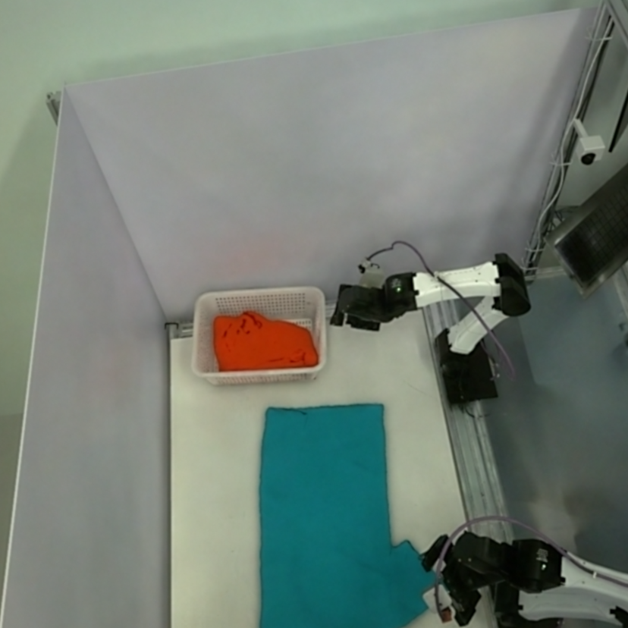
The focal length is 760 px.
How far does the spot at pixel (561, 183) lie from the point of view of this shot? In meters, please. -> 1.82 m.
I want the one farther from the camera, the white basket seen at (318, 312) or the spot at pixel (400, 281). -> Looks like the white basket seen at (318, 312).
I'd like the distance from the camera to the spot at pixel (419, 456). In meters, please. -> 1.90 m or so.
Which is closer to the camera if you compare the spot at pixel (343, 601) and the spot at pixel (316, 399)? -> The spot at pixel (343, 601) is closest.
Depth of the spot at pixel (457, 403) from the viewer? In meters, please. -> The camera is 1.95 m from the spot at pixel (457, 403).
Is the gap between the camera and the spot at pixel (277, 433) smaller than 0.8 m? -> No
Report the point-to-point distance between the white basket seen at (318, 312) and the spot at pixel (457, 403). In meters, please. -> Roughly 0.43 m in a straight line.
